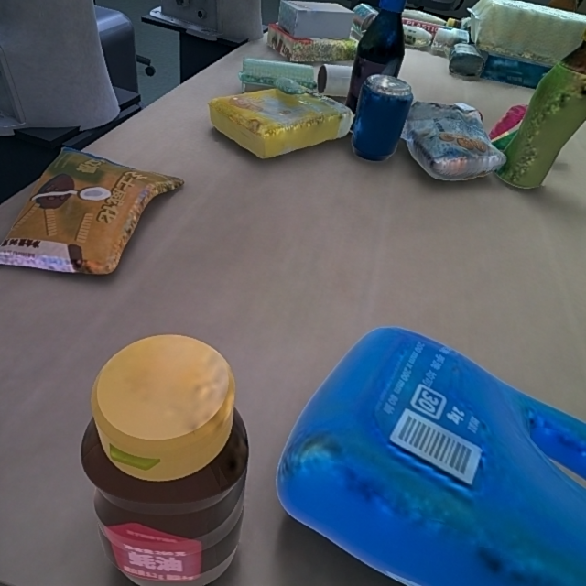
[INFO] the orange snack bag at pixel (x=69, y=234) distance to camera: 35.0 cm
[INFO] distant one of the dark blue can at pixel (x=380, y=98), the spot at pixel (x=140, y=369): The dark blue can at pixel (x=380, y=98)
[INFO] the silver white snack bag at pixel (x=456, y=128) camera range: 57.2 cm
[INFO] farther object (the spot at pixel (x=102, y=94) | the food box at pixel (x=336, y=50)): The food box at pixel (x=336, y=50)
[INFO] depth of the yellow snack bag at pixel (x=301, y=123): 53.2 cm
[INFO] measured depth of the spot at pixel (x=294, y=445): 20.4 cm
